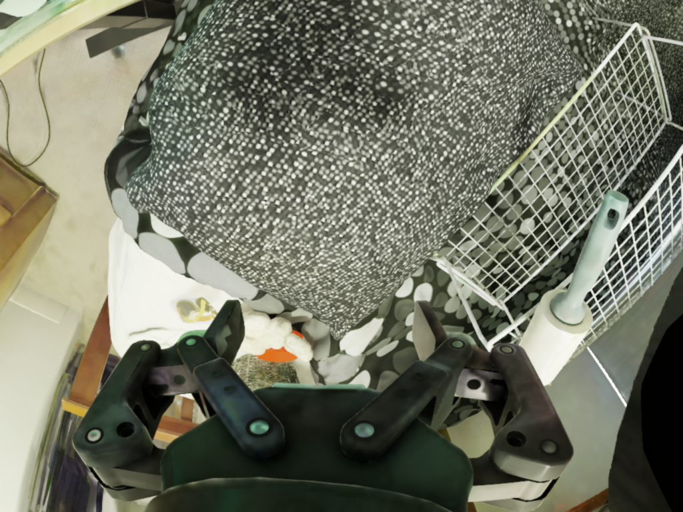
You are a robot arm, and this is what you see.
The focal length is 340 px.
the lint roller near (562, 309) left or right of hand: right
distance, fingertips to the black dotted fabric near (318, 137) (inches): 8
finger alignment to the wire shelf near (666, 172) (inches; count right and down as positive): (14, -4)
